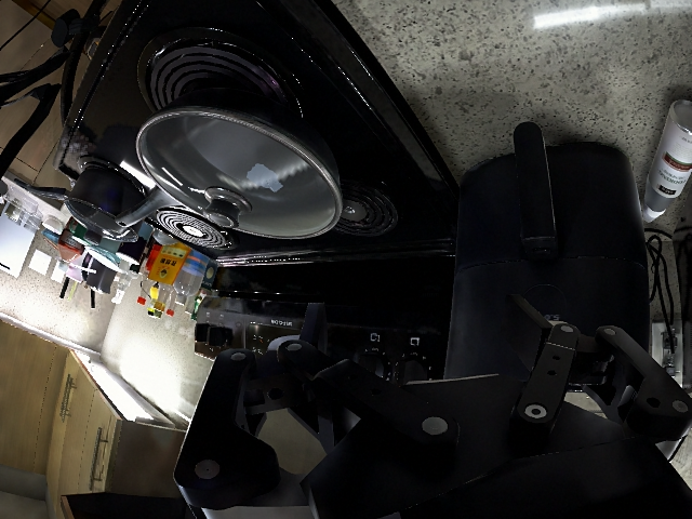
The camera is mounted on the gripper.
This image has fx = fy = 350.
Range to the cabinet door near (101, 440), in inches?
About 26.8 in.
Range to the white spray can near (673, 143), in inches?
About 9.2 in.
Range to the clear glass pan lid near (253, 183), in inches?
About 13.5 in.
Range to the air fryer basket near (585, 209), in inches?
About 12.1 in.
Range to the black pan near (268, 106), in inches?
About 11.7 in.
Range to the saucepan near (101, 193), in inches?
About 21.3 in.
